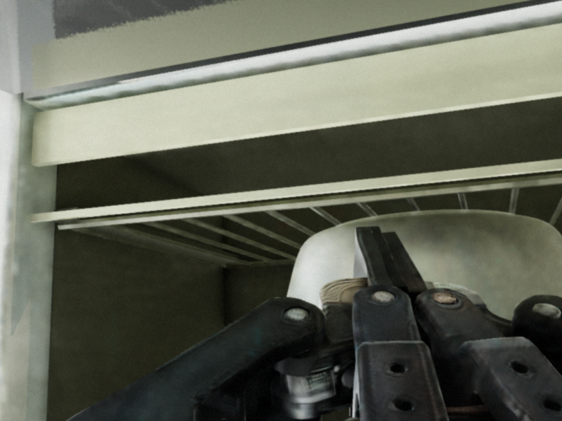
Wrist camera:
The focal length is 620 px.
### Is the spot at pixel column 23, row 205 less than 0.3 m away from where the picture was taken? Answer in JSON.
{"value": true}

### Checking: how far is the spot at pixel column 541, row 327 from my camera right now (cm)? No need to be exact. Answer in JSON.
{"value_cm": 12}

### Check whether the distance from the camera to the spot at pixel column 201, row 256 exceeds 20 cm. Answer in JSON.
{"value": true}

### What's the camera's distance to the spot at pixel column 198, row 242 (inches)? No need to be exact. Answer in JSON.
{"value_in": 15}

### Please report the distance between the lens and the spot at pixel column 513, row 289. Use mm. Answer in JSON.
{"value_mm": 214}

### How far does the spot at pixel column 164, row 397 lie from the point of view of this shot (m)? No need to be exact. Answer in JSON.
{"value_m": 0.09}

